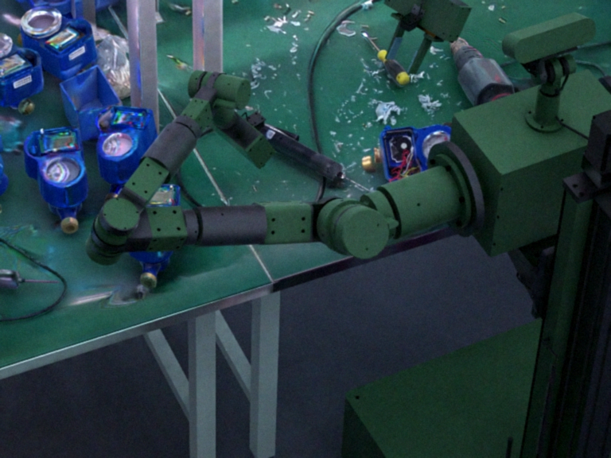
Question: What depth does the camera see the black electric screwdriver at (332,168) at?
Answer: 3.91 metres.

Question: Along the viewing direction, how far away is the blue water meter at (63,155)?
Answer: 3.82 metres.

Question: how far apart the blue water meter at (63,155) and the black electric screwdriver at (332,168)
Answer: 0.49 metres.

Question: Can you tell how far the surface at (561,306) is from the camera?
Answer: 3.62 metres.

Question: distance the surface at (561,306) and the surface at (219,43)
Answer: 0.81 metres.

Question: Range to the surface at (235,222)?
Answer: 3.50 metres.

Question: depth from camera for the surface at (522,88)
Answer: 4.05 metres.

